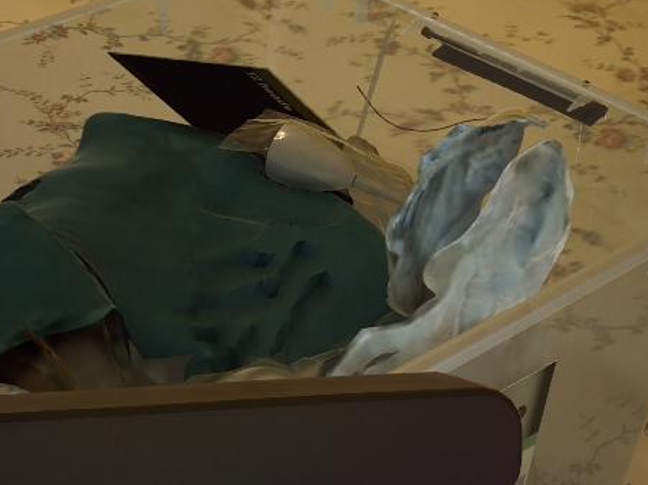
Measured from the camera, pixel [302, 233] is 111.0 cm away.
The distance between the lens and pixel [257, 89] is 119.6 cm.
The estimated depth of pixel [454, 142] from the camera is 93.4 cm.
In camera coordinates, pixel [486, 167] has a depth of 95.5 cm.
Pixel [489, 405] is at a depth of 51.1 cm.
